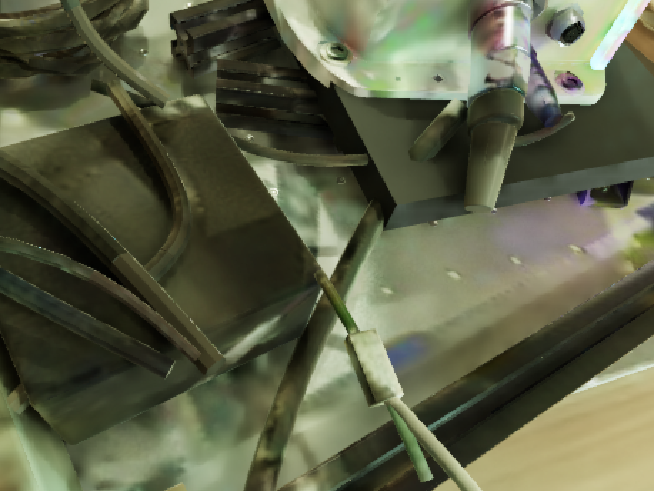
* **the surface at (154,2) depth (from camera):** 356 mm
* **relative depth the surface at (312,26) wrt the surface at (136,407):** 112 mm
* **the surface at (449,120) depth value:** 258 mm
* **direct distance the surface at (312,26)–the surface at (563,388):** 217 mm
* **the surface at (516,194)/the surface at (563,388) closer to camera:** The surface at (563,388)
